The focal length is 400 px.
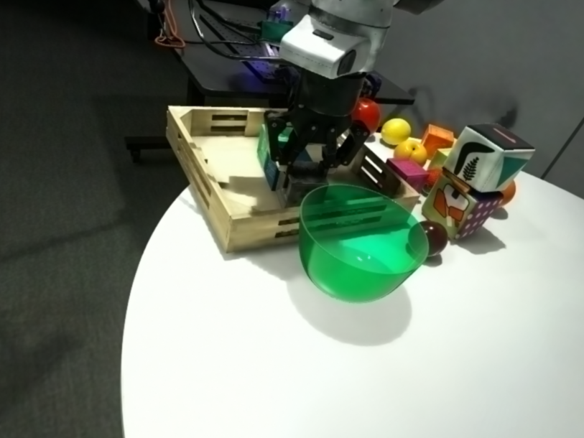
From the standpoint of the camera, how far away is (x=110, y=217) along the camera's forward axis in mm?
1553

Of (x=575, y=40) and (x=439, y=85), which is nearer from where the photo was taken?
(x=575, y=40)

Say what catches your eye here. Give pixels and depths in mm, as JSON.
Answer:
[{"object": "yellow lemon", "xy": [398, 131], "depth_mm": 817}, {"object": "green bowl", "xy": [382, 250], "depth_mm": 516}, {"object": "tray", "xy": [217, 166], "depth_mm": 622}, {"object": "printed cube", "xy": [498, 157], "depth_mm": 539}]

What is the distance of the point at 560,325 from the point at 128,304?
1.750 feet

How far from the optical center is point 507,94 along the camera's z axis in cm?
155.1

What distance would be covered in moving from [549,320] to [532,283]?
0.070 meters

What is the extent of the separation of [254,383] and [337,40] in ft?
1.095

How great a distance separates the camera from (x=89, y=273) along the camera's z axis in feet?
4.350

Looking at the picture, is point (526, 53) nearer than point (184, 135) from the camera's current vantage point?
No

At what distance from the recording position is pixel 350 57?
402 millimetres

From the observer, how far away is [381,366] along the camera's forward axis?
406mm

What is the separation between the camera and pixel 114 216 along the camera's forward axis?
1561 millimetres

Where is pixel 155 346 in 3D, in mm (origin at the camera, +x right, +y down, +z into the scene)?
(-124, 117, 368)

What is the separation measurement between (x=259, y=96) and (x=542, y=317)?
2.164 ft

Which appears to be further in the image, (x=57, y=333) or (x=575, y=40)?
(x=575, y=40)

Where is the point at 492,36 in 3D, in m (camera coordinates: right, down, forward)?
(0.787, -0.716, 1.576)

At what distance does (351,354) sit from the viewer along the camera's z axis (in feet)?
1.344

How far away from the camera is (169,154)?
6.507 feet
